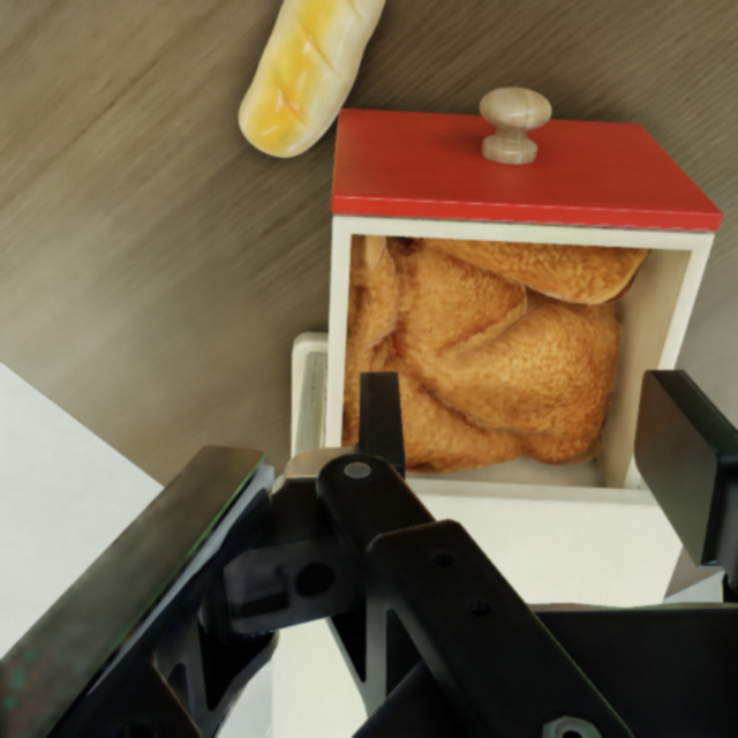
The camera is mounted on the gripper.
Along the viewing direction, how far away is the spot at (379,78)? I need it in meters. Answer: 0.315 m.
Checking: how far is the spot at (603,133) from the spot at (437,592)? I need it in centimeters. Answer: 25.2 cm.
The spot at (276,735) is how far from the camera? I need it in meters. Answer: 0.359 m.
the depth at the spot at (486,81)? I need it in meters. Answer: 0.316 m.
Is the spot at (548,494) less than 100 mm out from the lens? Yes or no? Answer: No.
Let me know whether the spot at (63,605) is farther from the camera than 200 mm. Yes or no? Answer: No.
